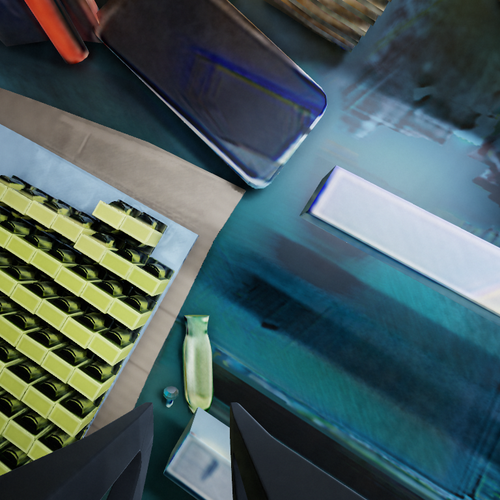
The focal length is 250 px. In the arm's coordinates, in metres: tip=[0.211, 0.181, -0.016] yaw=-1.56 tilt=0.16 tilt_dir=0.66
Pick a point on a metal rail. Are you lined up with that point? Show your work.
Metal rail: at (443, 243)
Where the gripper would land: (214, 348)
Offset right in the picture ≈ 0.093 m
Offset up in the picture ≈ 0.063 m
Picture right, in the arm's axes = (cos(yaw), sin(yaw)) = (cos(-1.56), sin(-1.56)) = (0.011, -1.000)
Picture up, in the arm's axes = (-sin(yaw), cos(yaw)) = (1.000, 0.011)
Move = offset right × picture right + offset up × picture up = 0.093 × (0.011, -1.000) + 0.063 × (1.000, 0.011) = (0.064, -0.092) m
New position = tip + move = (0.211, 0.181) + (0.064, -0.092) = (0.275, 0.089) m
Length of the move = √(0.064² + (-0.092)²) = 0.112 m
Lined up (within 0.02 m)? 0.112 ≥ 0.02, so no
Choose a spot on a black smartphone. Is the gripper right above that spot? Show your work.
Black smartphone: at (250, 90)
Where the gripper would land: (214, 348)
Offset right in the picture ≈ 0.027 m
Offset up in the picture ≈ 0.174 m
Picture right, in the arm's axes = (cos(yaw), sin(yaw)) = (cos(-1.56), sin(-1.56)) = (0.011, -1.000)
Picture up, in the arm's axes = (-sin(yaw), cos(yaw)) = (1.000, 0.011)
Move = offset right × picture right + offset up × picture up = 0.027 × (0.011, -1.000) + 0.174 × (1.000, 0.011) = (0.174, -0.025) m
New position = tip + move = (0.211, 0.181) + (0.174, -0.025) = (0.385, 0.156) m
Length of the move = √(0.174² + (-0.025)²) = 0.176 m
Lined up (within 0.02 m)? 0.176 ≥ 0.02, so no
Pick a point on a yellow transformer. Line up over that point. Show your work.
Yellow transformer: at (16, 198)
Where the gripper would land: (214, 348)
Offset right in the picture ≈ -0.125 m
Offset up in the picture ≈ 0.100 m
Picture right, in the arm's axes = (cos(yaw), sin(yaw)) = (cos(-1.56), sin(-1.56)) = (0.011, -1.000)
Picture up, in the arm's axes = (-sin(yaw), cos(yaw)) = (1.000, 0.011)
Move = offset right × picture right + offset up × picture up = -0.125 × (0.011, -1.000) + 0.100 × (1.000, 0.011) = (0.099, 0.126) m
New position = tip + move = (0.211, 0.181) + (0.099, 0.126) = (0.310, 0.307) m
Length of the move = √(0.099² + 0.126²) = 0.160 m
Lined up before moving (within 0.02 m)? 0.160 ≥ 0.02, so no
